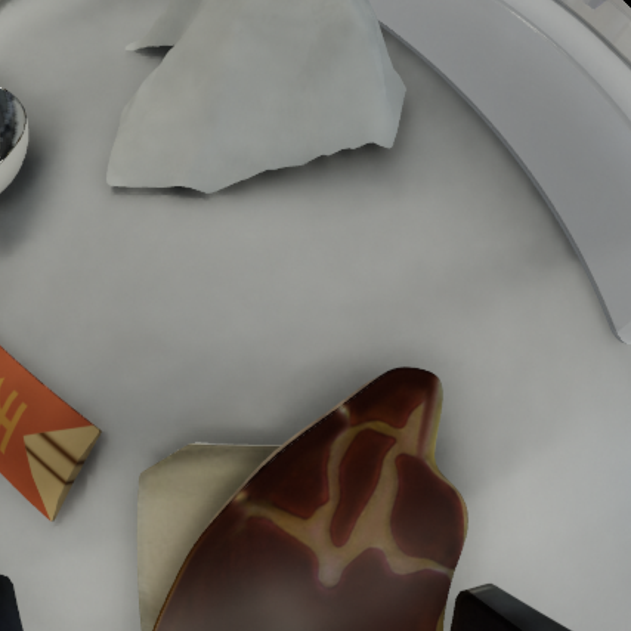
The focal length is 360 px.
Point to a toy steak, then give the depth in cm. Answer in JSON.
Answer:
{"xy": [336, 591], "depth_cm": 5.0}

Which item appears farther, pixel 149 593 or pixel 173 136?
pixel 173 136

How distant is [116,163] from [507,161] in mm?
131

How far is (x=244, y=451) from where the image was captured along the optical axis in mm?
67

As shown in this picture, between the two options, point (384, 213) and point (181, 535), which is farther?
point (384, 213)

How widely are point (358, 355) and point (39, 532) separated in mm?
94

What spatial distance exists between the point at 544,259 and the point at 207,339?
4.13 inches

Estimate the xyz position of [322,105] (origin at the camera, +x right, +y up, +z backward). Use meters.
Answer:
(0.004, 0.054, -0.083)

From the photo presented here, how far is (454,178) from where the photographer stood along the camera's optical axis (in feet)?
0.347

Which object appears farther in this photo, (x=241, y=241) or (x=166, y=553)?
(x=241, y=241)

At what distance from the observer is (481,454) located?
7.9 centimetres

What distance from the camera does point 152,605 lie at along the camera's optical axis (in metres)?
0.052

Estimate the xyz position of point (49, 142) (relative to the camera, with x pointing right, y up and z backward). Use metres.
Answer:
(-0.093, 0.070, -0.097)

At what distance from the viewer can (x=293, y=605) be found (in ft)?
0.159

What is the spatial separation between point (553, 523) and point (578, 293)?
7.2 cm

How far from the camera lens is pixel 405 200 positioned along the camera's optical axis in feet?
0.327

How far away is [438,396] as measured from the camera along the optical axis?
6.3 centimetres

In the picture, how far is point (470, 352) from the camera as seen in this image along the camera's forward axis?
0.286 feet

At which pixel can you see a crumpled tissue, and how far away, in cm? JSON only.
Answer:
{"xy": [260, 92], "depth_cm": 7.7}
